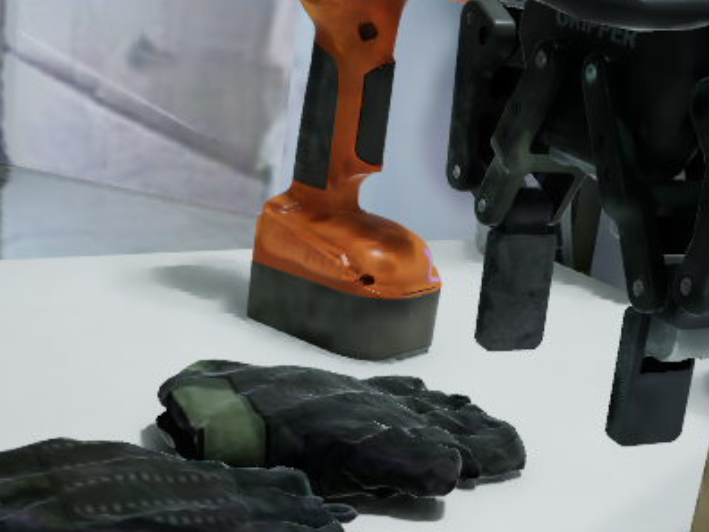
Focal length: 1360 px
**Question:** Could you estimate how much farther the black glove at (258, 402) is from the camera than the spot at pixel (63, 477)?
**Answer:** 0.091 metres

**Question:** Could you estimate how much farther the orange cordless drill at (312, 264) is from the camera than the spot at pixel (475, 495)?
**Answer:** 0.159 metres

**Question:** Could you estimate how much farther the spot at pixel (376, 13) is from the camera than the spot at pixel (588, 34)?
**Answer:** 0.379 metres

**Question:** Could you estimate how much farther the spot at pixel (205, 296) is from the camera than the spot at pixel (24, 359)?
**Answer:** 0.142 metres

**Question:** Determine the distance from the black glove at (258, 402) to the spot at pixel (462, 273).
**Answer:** 0.398 metres

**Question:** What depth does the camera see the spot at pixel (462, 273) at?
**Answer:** 0.969 metres

